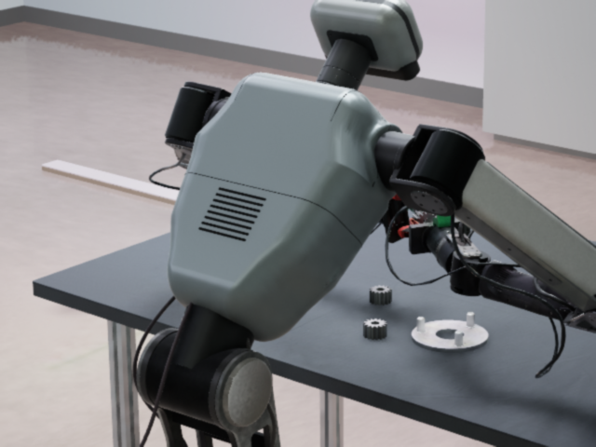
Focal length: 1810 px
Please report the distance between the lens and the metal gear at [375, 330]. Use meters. 3.23 metres
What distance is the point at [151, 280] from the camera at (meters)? 3.54 metres
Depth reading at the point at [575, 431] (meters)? 2.86 metres
